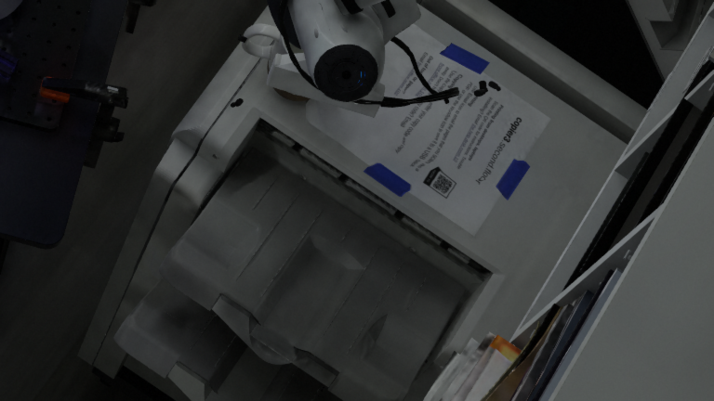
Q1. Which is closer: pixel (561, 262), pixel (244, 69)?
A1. Pixel (561, 262), it seems.

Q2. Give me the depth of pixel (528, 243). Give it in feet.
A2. Somewhere near 8.2 ft.

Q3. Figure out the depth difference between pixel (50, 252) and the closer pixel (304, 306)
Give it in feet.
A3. Close to 3.1 ft.

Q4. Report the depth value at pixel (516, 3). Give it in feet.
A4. 8.6 ft from the camera.

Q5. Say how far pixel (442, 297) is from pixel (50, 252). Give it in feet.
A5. It's about 3.5 ft.

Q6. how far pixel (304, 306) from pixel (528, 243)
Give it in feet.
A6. About 1.0 ft.

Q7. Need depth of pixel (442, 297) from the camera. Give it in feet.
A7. That's 8.3 ft.

